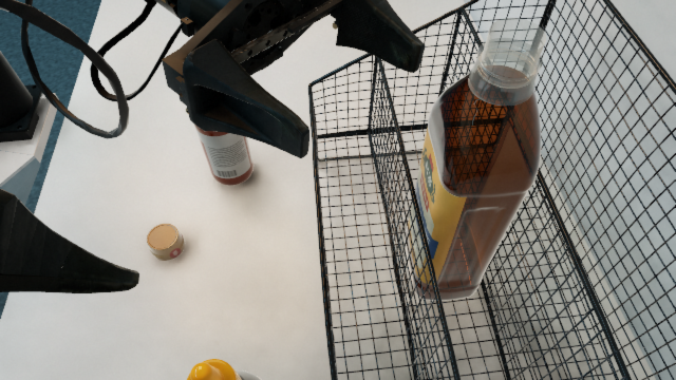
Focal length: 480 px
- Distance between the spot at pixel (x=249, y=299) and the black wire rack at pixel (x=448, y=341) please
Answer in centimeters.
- As the crow flies, the spot at pixel (x=249, y=299) to the black wire rack at pixel (x=448, y=341) is 24.1cm.
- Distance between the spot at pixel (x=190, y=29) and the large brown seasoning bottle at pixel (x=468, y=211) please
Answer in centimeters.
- As the crow flies, the spot at pixel (x=190, y=29) to the large brown seasoning bottle at pixel (x=468, y=211) is 21.2cm.
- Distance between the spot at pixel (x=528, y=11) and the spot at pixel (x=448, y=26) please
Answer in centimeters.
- As the crow flies, the spot at pixel (x=528, y=11) to the spot at pixel (x=448, y=26) is 17.6cm.
